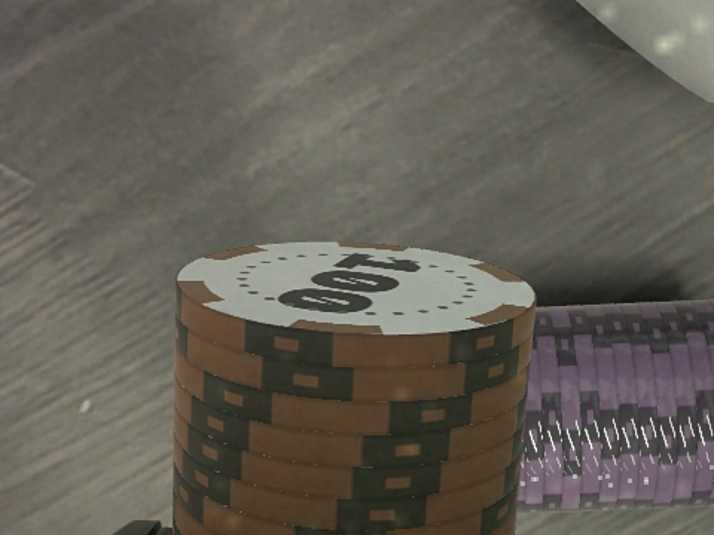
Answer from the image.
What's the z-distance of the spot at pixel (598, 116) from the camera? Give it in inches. Approx. 8.9 in.
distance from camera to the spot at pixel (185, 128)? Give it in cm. Approx. 23.3 cm.
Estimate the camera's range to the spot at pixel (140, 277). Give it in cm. Approx. 23.8 cm.
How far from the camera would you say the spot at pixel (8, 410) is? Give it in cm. Approx. 24.5 cm.
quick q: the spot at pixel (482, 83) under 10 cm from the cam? Nope.
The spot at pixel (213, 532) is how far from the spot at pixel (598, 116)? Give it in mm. Approx. 140 mm.
